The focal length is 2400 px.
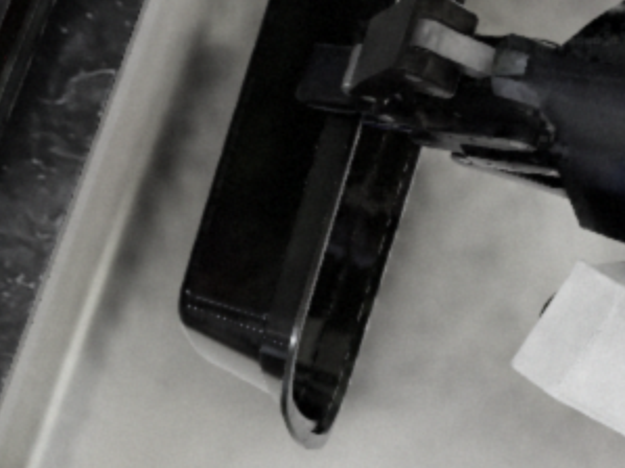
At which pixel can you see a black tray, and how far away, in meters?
(320, 220), 0.832 meters

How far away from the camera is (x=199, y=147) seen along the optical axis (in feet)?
3.329

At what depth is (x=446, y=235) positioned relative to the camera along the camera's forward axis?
1.009m

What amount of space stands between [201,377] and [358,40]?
0.685 ft

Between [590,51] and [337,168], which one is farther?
[337,168]

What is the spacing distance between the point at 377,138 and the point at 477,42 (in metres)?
0.223

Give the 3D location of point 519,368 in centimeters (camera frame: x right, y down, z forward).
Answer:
(5.9, 3.8, 68.4)

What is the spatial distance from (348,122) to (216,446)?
0.678ft

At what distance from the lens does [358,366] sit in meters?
0.998

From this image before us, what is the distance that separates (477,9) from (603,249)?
116 millimetres

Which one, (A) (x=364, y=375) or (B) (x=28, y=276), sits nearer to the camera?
(B) (x=28, y=276)

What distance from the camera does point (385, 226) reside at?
0.966m

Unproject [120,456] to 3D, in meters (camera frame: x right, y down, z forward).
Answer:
(-0.079, 0.092, 0.991)

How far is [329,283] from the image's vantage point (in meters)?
0.959

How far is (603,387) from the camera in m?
0.686

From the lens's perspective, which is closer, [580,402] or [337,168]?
[580,402]

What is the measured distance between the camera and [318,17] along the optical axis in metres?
0.854

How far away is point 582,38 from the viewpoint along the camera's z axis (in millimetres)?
741
